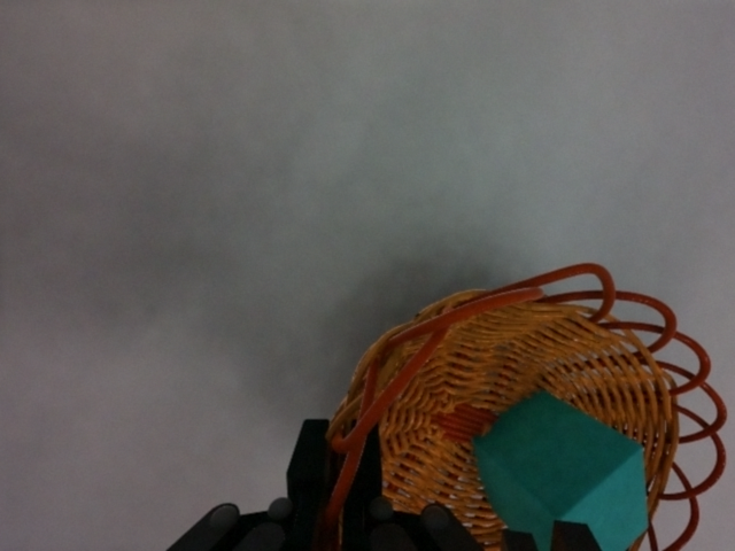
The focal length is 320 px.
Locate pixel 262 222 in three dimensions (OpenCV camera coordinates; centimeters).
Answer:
(-3.7, -1.9, 11.2)

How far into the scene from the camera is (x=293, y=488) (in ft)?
0.22

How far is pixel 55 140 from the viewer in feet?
0.29

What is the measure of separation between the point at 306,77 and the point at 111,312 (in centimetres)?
9.9

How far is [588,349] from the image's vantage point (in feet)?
0.40

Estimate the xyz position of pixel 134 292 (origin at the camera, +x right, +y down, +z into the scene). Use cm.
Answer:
(-7.3, 0.5, 10.1)

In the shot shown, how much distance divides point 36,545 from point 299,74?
0.575 feet

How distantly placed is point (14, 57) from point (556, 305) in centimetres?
16.1

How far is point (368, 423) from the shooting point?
0.06 metres

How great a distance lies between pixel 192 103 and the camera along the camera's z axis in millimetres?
99

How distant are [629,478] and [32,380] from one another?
0.19 meters

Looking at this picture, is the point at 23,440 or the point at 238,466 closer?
the point at 23,440

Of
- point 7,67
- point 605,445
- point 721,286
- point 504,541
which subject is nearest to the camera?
point 504,541

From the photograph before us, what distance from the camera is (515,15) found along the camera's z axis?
138 millimetres

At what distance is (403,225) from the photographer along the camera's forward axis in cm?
13.4

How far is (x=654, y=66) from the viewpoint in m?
0.18

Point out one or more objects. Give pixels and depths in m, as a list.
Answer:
- orange basket [505,316]: 0.098 m

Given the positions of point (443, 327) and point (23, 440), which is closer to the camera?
point (443, 327)
